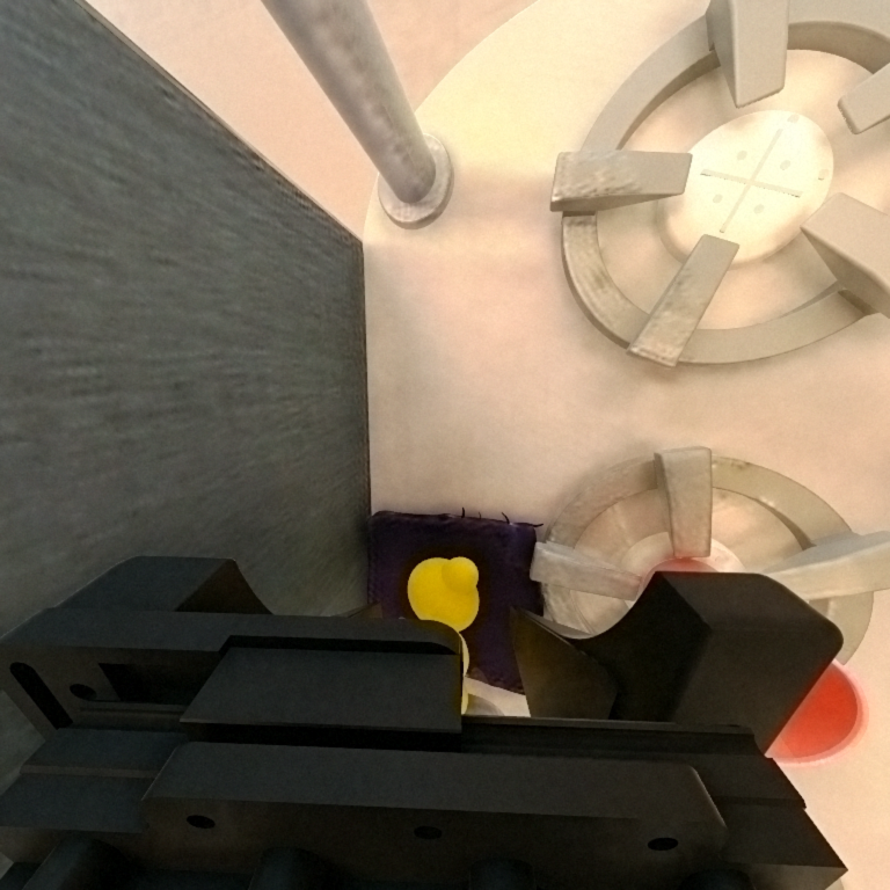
Check the distance from my fingertips to the spot at x=621, y=65.
1: 42.3 centimeters 2: 25.7 centimeters
=> 2
Can you tell me how I should move the hand, sideways, vertically and forward or back, to get to the spot at x=617, y=0?
1: left by 7.0 centimeters, up by 25.9 centimeters, forward by 7.6 centimeters 2: left by 7.0 centimeters, down by 25.9 centimeters, forward by 7.6 centimeters 3: right by 7.0 centimeters, up by 25.9 centimeters, forward by 7.6 centimeters 4: right by 7.0 centimeters, down by 25.9 centimeters, forward by 7.6 centimeters
=> 3
If you want to line up with the spot at x=888, y=327, is it a left or a right move?
1: left 2: right
=> 2
Forward gap along the gripper's pointing direction between gripper tips and the spot at x=888, y=327 in centimeters?
=> 2.0 centimeters.
